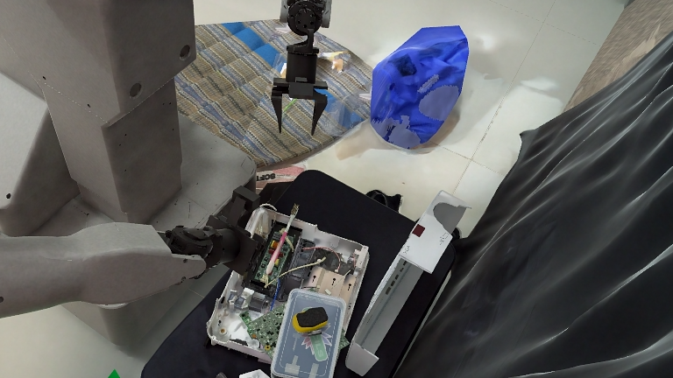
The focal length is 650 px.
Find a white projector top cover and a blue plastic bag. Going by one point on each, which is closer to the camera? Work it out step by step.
White projector top cover: at (421, 251), depth ≈ 113.8 cm
Blue plastic bag: at (416, 108), depth ≈ 189.7 cm
Comparison: 113.8 < 189.7
Answer: white projector top cover
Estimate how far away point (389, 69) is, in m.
1.945
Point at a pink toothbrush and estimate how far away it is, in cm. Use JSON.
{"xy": [293, 209], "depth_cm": 138.8}
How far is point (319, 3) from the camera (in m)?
1.252
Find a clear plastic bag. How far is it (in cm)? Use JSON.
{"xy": [338, 119], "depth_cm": 196.3}
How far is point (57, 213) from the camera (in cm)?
141.6
